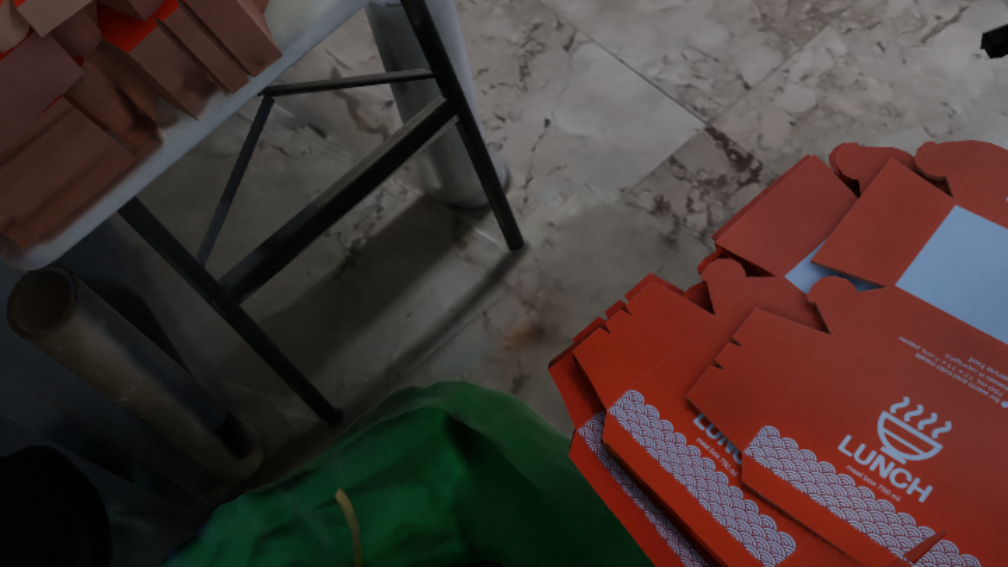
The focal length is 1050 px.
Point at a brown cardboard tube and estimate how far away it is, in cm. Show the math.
Location: (130, 374)
Endpoints: (114, 401), (159, 348)
Apparent size = √((159 - 114)² + (401 - 348)²) = 70 px
Real size ≈ 9.0 cm
Distance from the camera = focal length × real size / apparent size = 1050 × 9.0 / 70 = 135.0 cm
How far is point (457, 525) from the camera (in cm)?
125.9
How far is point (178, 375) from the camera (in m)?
1.460
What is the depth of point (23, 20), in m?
0.944
